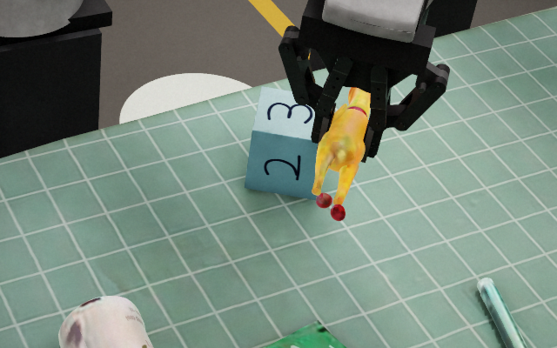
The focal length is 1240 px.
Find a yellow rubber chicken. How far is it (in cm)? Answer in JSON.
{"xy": [344, 147], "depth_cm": 97.4}
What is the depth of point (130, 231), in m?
1.079
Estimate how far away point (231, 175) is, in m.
1.151
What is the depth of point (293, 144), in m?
1.098
